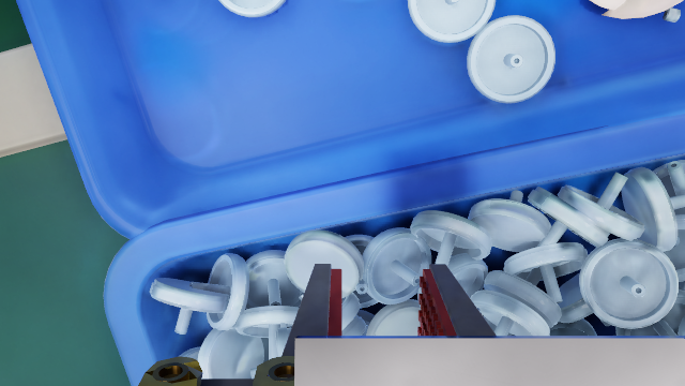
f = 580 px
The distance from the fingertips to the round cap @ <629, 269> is 10.4 cm.
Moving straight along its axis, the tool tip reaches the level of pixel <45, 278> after 10.1 cm.
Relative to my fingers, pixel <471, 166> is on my right.
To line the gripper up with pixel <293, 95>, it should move 3.0 cm to the left and 5.2 cm up.
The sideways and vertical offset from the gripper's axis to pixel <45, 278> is 14.8 cm to the left and 3.3 cm down.
